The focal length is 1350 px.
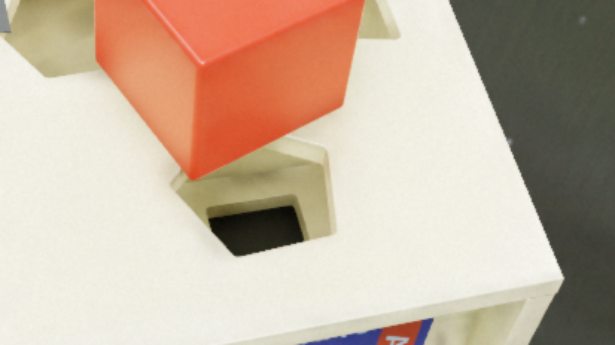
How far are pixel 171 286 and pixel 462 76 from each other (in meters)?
0.101

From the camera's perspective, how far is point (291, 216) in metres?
0.500

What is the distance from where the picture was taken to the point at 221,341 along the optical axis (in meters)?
0.310

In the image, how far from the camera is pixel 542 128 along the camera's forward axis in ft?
1.763

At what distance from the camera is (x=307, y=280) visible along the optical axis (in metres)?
0.321

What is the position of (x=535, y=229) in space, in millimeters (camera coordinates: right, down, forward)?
(57, 15, 337)

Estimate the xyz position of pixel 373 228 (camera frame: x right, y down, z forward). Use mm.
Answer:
(16, 14, 332)

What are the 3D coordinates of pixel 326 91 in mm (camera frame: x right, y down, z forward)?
(5, -20, 340)

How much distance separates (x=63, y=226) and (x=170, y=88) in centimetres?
4.1

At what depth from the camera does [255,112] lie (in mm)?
326

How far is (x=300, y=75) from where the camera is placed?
325mm

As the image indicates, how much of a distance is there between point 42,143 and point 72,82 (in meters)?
0.020

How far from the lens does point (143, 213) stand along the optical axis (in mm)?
327

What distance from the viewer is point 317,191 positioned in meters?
0.497

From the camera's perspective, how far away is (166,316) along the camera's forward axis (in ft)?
1.024
